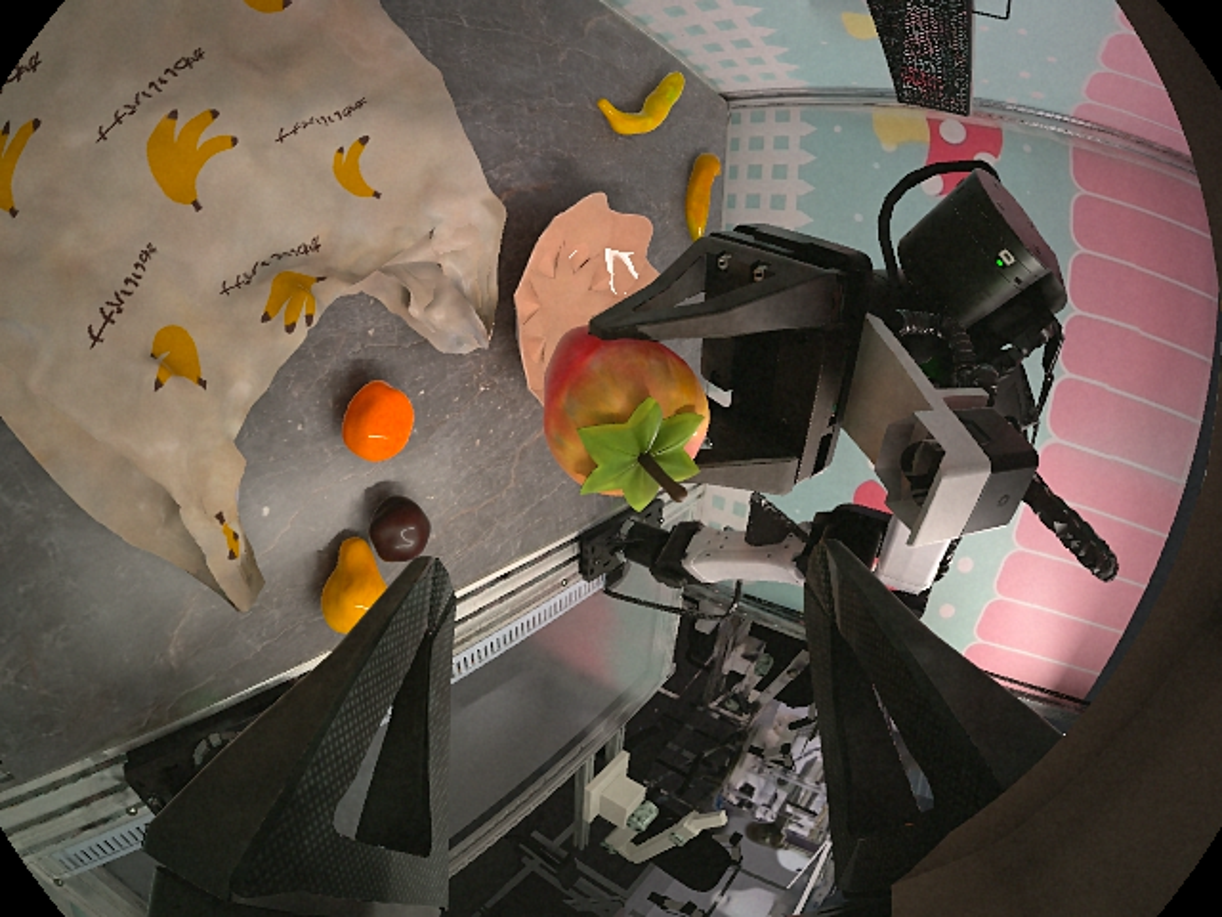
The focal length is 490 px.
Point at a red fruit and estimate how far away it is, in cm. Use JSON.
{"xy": [650, 394], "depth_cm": 13.6}
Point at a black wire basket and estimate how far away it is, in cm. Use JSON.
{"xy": [888, 18], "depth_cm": 22.6}
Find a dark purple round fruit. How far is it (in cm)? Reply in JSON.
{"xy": [401, 539], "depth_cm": 38.5}
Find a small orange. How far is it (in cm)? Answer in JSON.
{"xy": [369, 430], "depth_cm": 33.1}
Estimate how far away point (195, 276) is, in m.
0.197
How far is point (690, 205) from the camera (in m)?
0.672
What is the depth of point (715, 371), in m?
0.224
